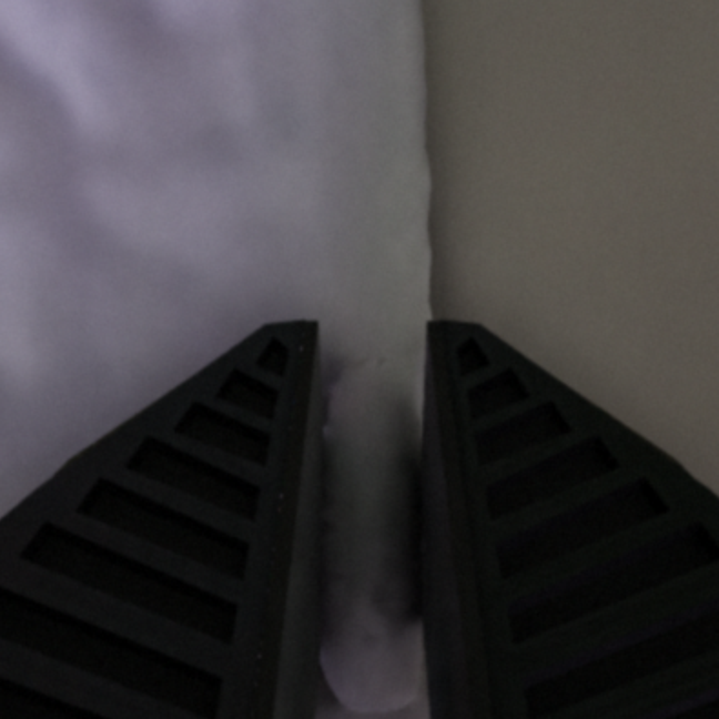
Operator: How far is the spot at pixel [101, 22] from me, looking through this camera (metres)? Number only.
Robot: 0.107
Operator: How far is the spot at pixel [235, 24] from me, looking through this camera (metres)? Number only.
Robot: 0.103
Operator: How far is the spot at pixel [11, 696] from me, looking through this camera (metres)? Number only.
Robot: 0.047
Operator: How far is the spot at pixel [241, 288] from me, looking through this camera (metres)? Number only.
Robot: 0.100
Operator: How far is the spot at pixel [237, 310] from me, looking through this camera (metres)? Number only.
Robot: 0.099
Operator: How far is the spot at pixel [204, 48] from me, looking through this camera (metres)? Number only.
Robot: 0.104
